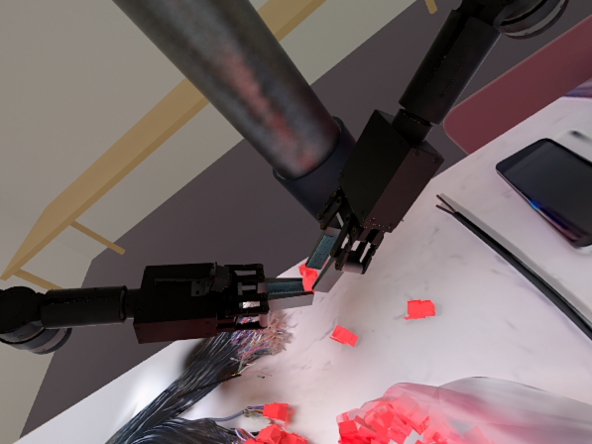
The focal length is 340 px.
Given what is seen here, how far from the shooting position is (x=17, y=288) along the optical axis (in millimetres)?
411

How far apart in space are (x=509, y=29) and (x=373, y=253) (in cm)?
24.3

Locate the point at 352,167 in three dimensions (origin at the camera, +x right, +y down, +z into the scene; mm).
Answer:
(64, -62, 393)

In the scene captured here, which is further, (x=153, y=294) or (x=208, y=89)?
(x=208, y=89)

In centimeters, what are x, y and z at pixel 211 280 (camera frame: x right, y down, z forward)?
(-10.3, 7.2, 42.1)

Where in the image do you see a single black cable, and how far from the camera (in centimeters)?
(521, 266), 38.6 centimeters

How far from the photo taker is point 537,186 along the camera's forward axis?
1.382 ft

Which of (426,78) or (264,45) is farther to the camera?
(264,45)

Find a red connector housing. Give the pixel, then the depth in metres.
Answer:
(275, 411), 0.455 metres

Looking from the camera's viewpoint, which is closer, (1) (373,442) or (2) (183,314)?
(1) (373,442)

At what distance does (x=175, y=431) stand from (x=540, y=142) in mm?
681

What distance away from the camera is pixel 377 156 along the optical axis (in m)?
0.35

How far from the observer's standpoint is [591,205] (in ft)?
1.23

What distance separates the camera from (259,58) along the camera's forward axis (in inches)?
18.17

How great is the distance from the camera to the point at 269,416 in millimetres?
456

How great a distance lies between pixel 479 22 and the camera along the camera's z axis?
27.3cm

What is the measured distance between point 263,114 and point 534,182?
366 millimetres

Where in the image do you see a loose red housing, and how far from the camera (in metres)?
(414, 311), 0.419 metres

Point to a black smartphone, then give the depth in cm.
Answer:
(562, 199), 39.5 cm

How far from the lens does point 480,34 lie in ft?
0.91

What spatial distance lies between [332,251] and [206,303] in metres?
0.17
